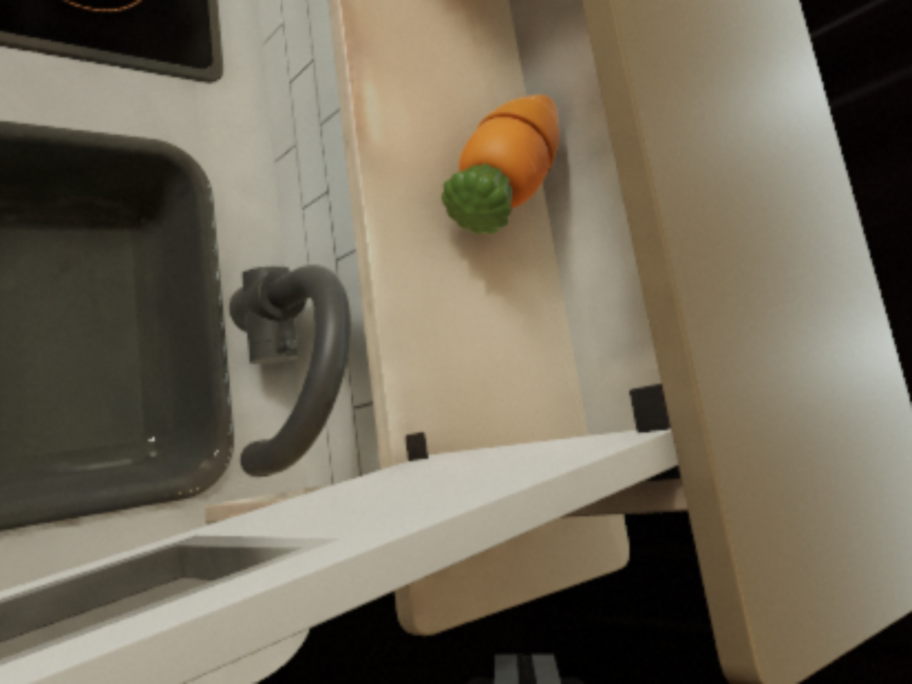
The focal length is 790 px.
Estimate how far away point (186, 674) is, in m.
0.122
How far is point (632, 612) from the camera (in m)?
1.226
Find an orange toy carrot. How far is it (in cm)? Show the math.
Pixel: (544, 118)
Opposite edges: (501, 104), (558, 140)
Span in pixels = sqrt((558 - 501)**2 + (140 - 104)**2) = 67 px
True span ~ 3.0 cm
Depth = focal length * true span / span in pixels = 790 * 3.0 / 67 = 35.4 cm
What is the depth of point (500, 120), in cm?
34.1
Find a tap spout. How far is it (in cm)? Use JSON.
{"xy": [316, 393], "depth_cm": 42.5}
